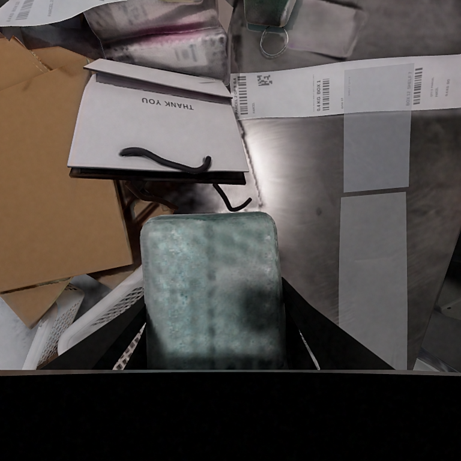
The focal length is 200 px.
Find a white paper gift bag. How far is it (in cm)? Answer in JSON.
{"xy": [183, 143], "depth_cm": 21.5}
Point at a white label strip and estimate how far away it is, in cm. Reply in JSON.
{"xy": [317, 81], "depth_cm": 32.3}
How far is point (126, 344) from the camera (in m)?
0.085
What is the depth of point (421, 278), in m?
0.320
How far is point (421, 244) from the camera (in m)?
0.318
